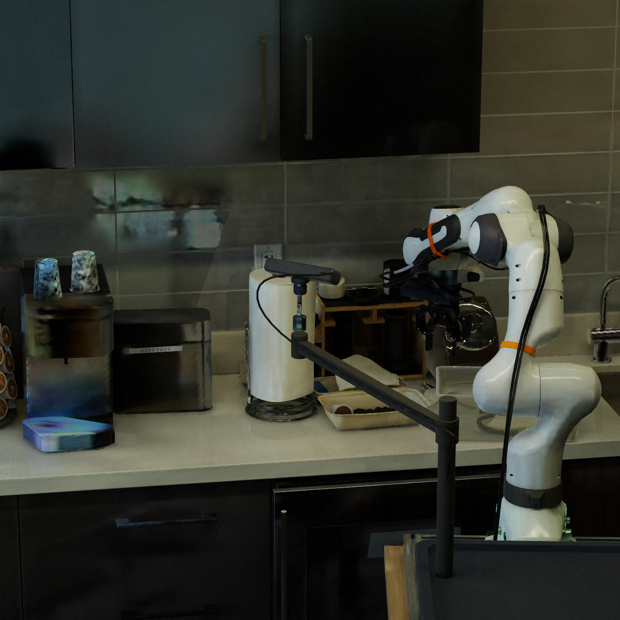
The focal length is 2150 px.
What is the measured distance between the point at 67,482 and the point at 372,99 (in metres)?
1.065

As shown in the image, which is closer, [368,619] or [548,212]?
[548,212]

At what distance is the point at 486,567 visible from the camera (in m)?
3.971

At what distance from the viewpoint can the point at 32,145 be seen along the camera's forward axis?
15.149 ft

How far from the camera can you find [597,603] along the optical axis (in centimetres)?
382.5

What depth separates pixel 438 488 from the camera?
3.876 metres

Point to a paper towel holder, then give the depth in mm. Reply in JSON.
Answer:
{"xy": [315, 406], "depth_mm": 4937}

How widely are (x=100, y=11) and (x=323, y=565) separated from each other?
4.234ft

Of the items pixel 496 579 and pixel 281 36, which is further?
pixel 281 36

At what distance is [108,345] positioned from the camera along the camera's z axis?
183.95 inches

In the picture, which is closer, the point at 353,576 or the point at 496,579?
the point at 496,579

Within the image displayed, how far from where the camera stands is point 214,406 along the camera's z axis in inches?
195.87

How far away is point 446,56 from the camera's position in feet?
15.475

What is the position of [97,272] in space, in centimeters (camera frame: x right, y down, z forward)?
(-46.8, -8.3, 472.8)

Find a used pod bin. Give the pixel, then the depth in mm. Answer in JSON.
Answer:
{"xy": [133, 373], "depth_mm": 4893}

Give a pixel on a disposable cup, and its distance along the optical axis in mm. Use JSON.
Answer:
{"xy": [85, 264], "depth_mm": 4694}

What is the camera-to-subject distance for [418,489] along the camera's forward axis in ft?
15.329

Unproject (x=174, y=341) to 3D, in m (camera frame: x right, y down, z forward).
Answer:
(-0.307, 0.072, 4.878)

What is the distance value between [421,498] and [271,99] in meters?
0.926

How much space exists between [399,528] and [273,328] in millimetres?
529
